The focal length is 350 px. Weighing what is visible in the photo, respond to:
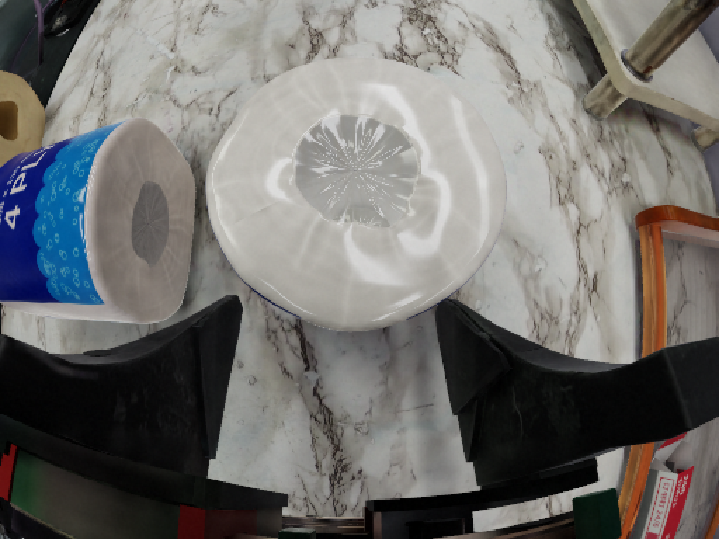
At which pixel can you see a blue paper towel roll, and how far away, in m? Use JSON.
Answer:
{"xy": [117, 223], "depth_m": 0.132}

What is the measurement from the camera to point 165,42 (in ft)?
0.813

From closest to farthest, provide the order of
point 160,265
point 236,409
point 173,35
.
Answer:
point 160,265, point 236,409, point 173,35

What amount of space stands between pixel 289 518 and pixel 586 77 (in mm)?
372

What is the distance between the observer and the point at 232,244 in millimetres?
106

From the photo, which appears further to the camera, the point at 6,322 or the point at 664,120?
the point at 664,120

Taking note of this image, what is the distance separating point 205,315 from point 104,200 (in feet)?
0.236

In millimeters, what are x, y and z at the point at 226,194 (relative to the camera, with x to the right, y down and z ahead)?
(-44, -25, 109)

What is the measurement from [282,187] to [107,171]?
0.086 metres

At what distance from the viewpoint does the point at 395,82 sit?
11.8 cm

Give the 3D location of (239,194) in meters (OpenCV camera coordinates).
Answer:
(-0.040, -0.025, 0.109)

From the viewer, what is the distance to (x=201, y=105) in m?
0.232

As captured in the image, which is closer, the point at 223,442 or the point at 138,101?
the point at 223,442

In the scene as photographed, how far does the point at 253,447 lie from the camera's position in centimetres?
19.1

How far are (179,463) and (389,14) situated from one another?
0.335 meters

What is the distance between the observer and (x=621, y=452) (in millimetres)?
185

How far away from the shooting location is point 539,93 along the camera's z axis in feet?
0.766

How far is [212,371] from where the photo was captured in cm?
11.5
